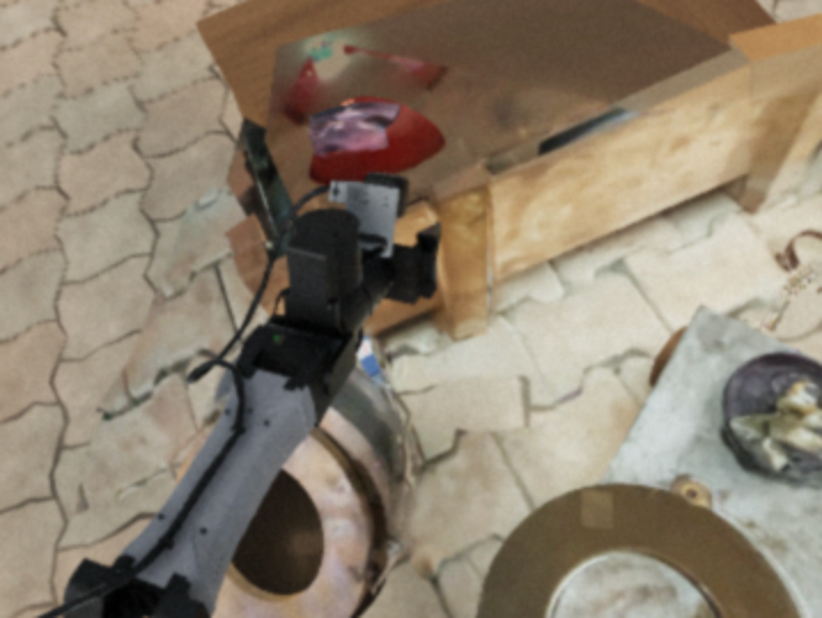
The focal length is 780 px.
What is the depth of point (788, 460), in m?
0.857
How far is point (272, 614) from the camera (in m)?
1.139
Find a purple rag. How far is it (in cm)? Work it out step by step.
Position in the image: (366, 116)
Opposite edges: (308, 136), (394, 121)
Size in pixels = sqrt((394 - 308)^2 + (136 - 121)^2) = 87 px
Physical size ≈ 12.0 cm
Depth = focal length * physical size / size in pixels = 780 * 12.0 / 87 = 107.6 cm
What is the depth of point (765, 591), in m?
0.790
